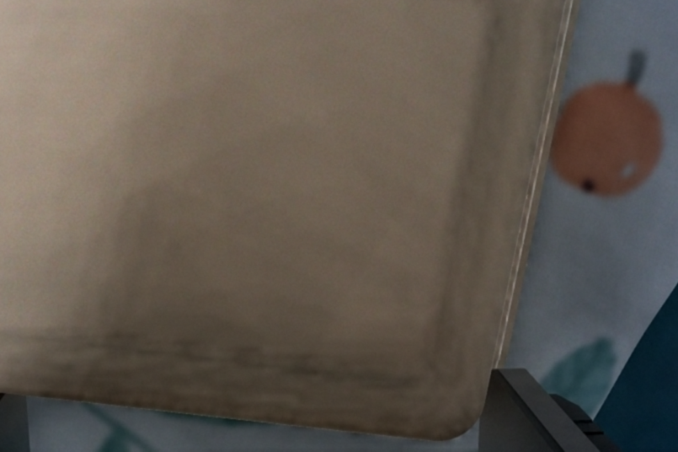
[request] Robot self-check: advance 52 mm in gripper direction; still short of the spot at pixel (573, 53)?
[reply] No.
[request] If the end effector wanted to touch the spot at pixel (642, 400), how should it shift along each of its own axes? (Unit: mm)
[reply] 90 to the right / 11 down / 26 forward
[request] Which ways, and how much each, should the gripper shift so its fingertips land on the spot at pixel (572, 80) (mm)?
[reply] 68 to the right / 62 up / 25 forward
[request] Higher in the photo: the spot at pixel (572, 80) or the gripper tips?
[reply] The spot at pixel (572, 80).
